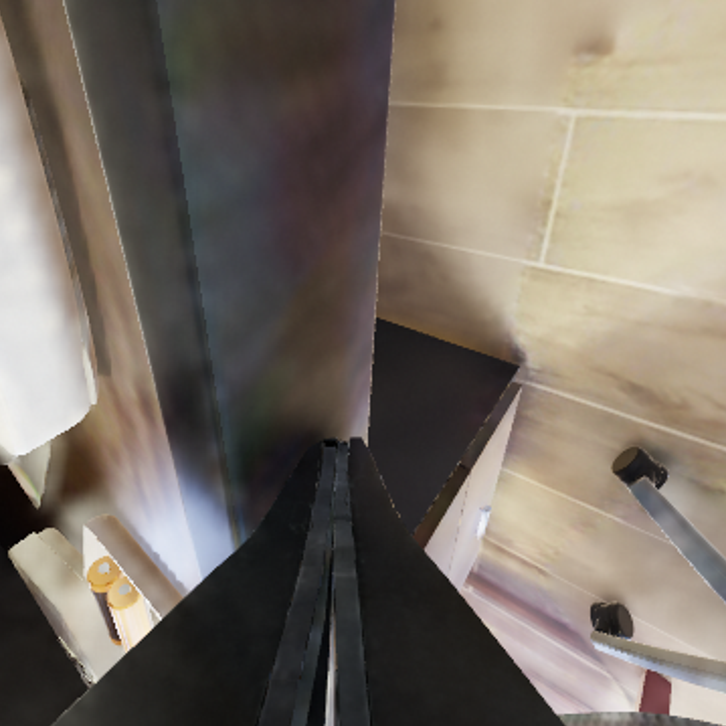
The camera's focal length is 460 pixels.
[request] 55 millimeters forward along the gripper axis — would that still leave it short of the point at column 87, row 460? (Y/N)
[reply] N
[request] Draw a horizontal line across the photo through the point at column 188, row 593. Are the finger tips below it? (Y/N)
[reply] N
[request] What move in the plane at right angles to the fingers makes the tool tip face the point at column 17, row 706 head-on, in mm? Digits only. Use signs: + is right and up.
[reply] [-243, -353]
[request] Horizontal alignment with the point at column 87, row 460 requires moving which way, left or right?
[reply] left
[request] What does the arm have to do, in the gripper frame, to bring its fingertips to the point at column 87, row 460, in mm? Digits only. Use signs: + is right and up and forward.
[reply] [-76, -31, 26]
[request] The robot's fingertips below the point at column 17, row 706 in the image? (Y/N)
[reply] N
